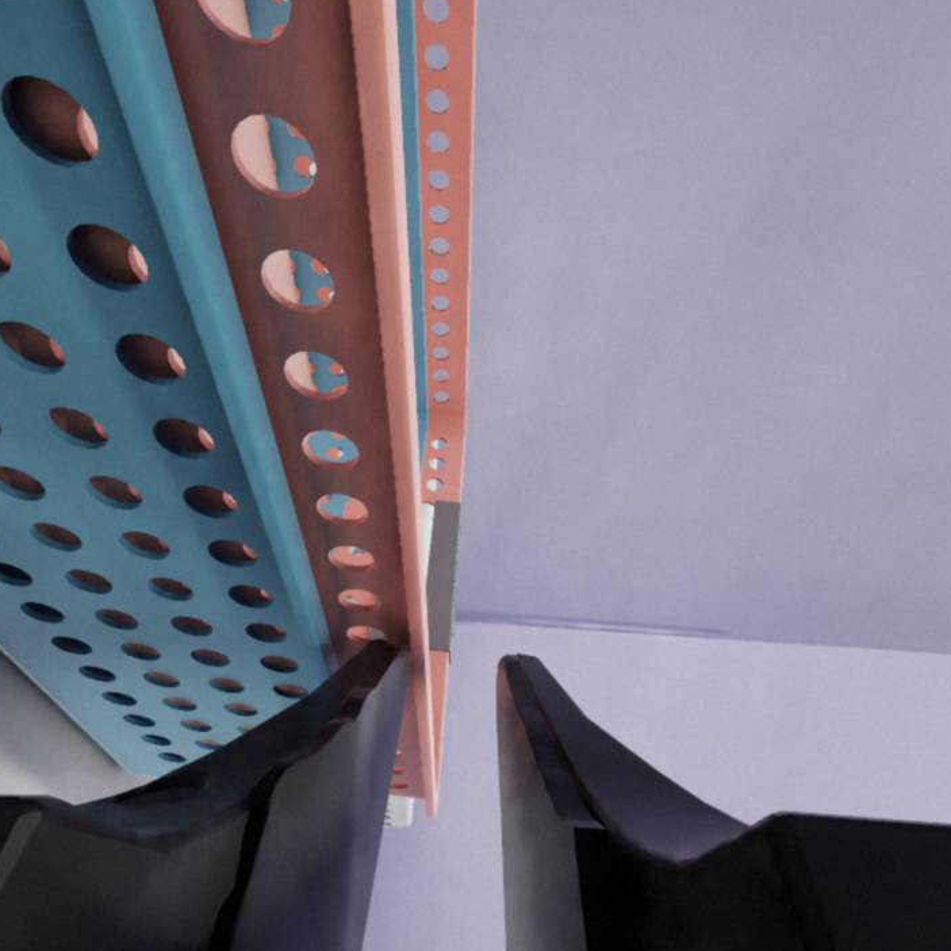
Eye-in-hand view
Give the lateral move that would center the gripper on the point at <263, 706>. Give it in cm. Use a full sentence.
The TCP must translate sideways to align with the point at <263, 706>, by 5.2 cm left.
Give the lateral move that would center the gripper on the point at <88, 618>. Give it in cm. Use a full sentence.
The TCP must translate sideways to align with the point at <88, 618>, by 7.9 cm left.
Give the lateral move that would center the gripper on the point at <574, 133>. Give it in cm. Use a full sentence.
The TCP must translate sideways to align with the point at <574, 133>, by 6.0 cm right.
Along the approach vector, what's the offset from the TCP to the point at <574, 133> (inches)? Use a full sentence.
The axial distance from the jaws to the point at <574, 133> is 15.4 in.
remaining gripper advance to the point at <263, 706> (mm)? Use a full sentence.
Counting only the direction the gripper points, the point at <263, 706> is ahead of the jaw tips by 9 mm.
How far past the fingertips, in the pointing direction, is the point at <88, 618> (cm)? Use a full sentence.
Ignoring sideways offset, the point at <88, 618> is ahead of the fingertips along the gripper's pointing direction by 0.5 cm.
